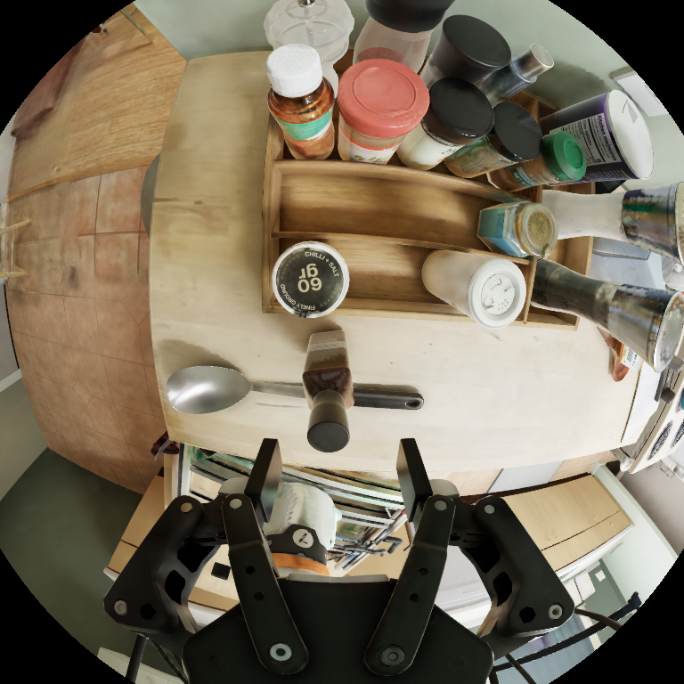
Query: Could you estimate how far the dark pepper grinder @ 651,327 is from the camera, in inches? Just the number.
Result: 4.0
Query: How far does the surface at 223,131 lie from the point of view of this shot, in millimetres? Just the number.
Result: 211
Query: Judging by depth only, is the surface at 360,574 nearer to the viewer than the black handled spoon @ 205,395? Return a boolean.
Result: False
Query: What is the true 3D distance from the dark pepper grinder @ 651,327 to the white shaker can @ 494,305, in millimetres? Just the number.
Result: 129
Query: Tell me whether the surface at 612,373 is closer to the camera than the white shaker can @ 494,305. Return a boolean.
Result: False
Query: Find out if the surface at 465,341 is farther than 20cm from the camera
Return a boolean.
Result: True
